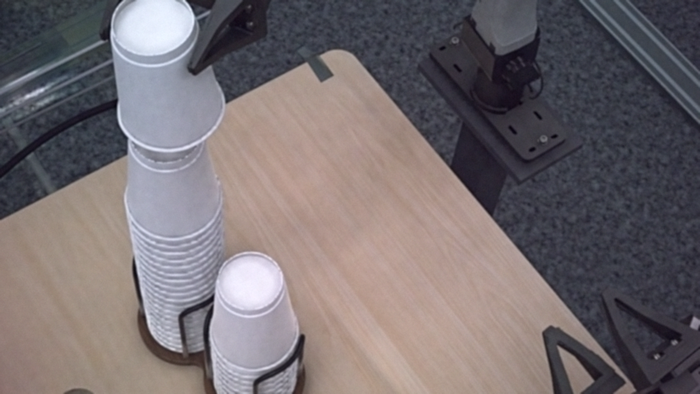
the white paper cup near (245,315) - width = 81 millimeters
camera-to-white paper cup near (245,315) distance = 1047 millimeters
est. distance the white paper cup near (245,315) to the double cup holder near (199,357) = 233 millimeters
